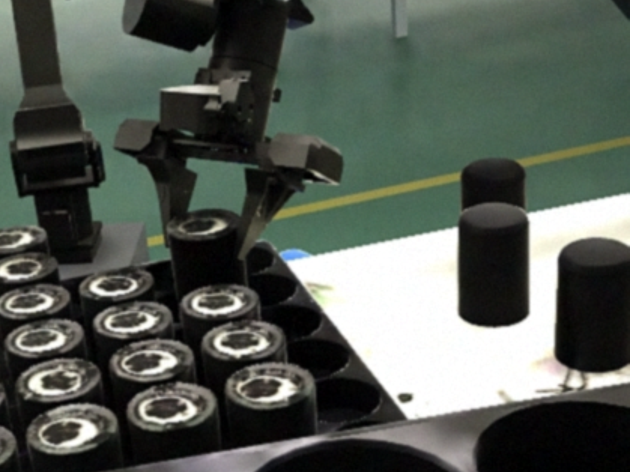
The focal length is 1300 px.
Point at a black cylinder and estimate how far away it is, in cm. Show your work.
Pixel: (493, 224)
Edge pixels: (493, 203), (493, 327)
Apparent size = 327 - 203 = 124 px
Physical size ≈ 10.6 cm
Distance = focal length × physical size / apparent size = 1300 × 10.6 / 124 = 111.1 cm
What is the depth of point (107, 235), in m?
1.40
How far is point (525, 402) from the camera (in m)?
0.40
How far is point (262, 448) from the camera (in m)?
0.39
